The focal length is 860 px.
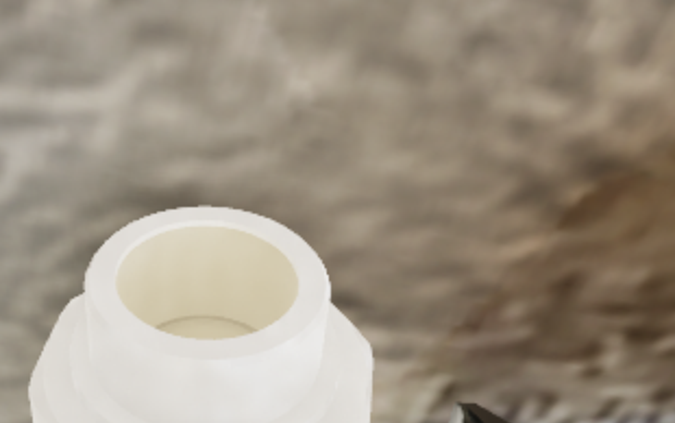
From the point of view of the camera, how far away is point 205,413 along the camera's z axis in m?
0.132

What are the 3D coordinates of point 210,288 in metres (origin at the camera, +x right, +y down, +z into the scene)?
(-0.025, 0.016, 0.163)

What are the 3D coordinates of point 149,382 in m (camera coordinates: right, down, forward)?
(-0.029, 0.027, 0.129)

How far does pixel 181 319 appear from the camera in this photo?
6.50 inches

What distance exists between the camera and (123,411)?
13.6 centimetres

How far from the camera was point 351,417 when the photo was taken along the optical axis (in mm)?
146

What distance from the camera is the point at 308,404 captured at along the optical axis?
0.143 metres

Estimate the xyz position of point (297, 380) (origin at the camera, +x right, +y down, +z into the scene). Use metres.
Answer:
(-0.007, 0.028, 0.139)

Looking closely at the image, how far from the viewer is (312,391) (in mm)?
145

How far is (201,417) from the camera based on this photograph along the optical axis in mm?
132

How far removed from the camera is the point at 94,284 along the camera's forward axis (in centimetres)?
13.7

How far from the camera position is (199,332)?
16.7cm
